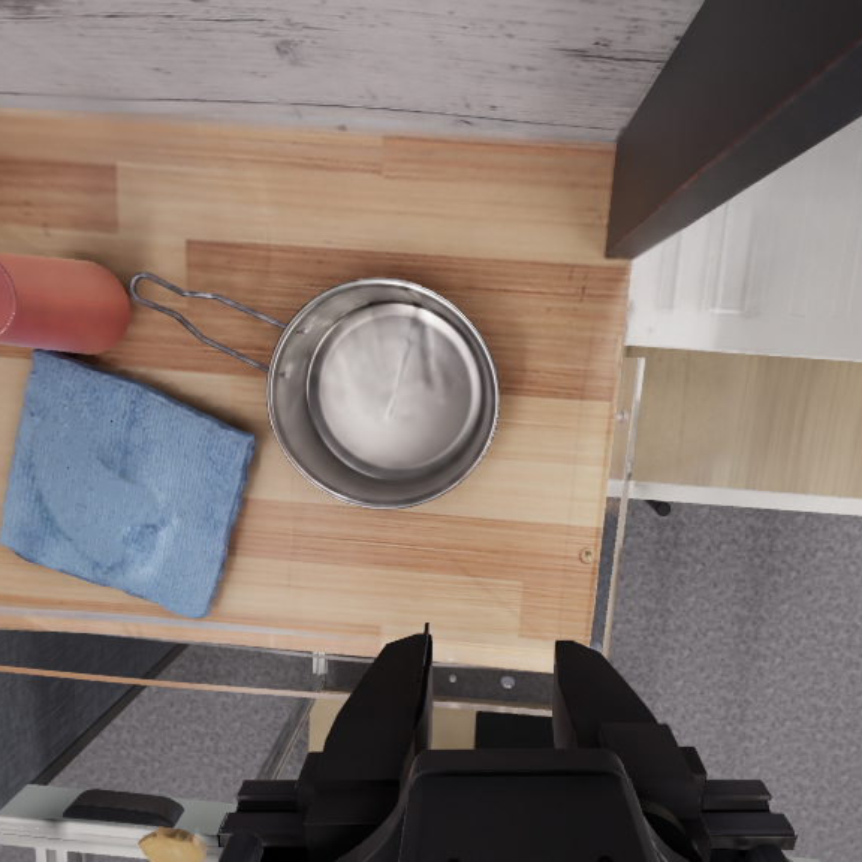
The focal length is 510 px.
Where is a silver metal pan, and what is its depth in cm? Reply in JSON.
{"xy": [364, 392], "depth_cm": 23.8}
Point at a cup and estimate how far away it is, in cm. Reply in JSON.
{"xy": [84, 312], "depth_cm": 21.3}
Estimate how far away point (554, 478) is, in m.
0.24
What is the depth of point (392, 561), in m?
0.25
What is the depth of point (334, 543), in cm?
25.2
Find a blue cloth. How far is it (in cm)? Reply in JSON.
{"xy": [159, 523], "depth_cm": 24.3}
